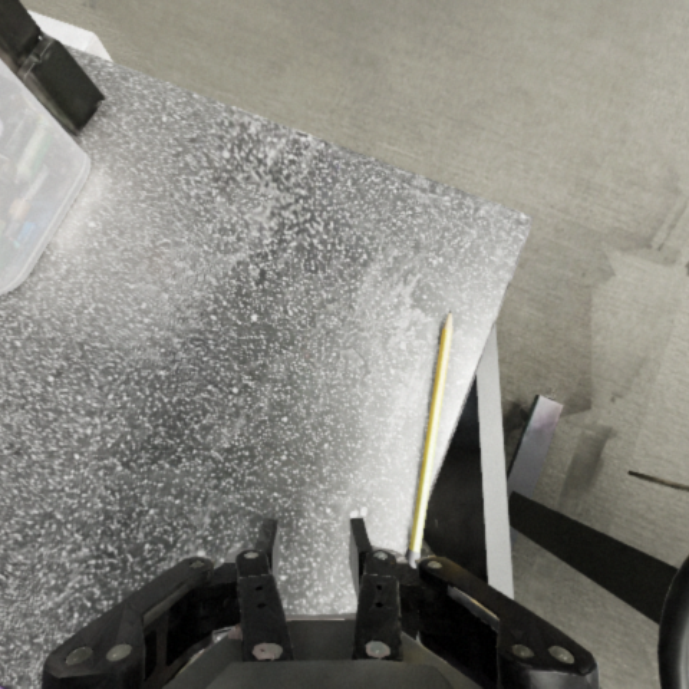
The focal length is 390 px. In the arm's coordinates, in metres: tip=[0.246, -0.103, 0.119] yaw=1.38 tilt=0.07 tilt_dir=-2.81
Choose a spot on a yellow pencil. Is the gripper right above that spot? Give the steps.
Yellow pencil: at (447, 340)
Where the gripper would land: (315, 497)
Error right in the image: about 0.094 m
Error up in the image: about 0.110 m
Image right, in the arm's axes = (cos(yaw), sin(yaw)) = (cos(1.38), sin(1.38)) = (0.190, 0.982)
Image up, in the arm's axes = (-sin(yaw), cos(yaw)) = (-0.982, 0.190)
Move = error right * image right + error up * image up = 0.094 * (0.190, 0.982) + 0.110 * (-0.982, 0.190) = (-0.090, 0.113) m
Target = tip + move = (0.246, -0.103) + (-0.090, 0.113) = (0.156, 0.010) m
Distance to move = sqrt((-0.090)^2 + 0.113^2) = 0.144 m
Lined up (within 0.02 m)? 0.144 >= 0.02, so no
